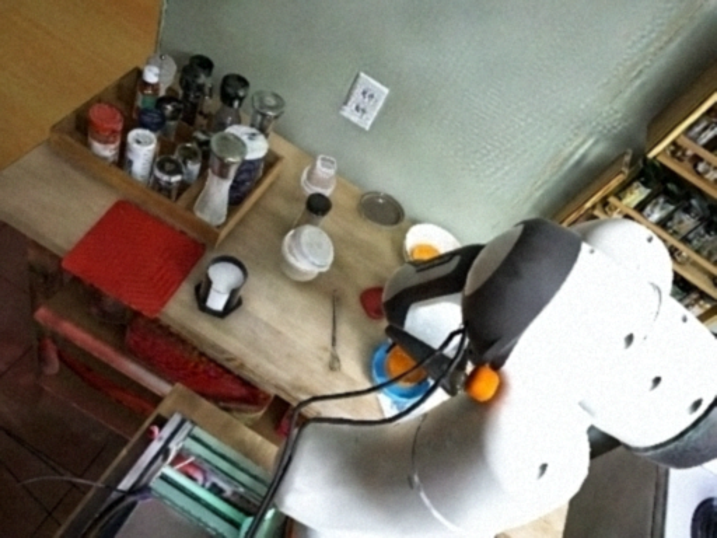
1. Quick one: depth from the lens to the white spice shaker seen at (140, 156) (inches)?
43.0 inches from the camera.
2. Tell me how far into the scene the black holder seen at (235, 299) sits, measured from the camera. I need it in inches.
Looks like 42.1 inches.
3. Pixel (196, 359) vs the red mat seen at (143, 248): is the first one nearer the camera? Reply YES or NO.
NO
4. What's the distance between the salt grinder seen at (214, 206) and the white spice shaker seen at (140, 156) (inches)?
Straight line: 6.1 inches.
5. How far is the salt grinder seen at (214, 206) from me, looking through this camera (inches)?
Its depth is about 44.9 inches.
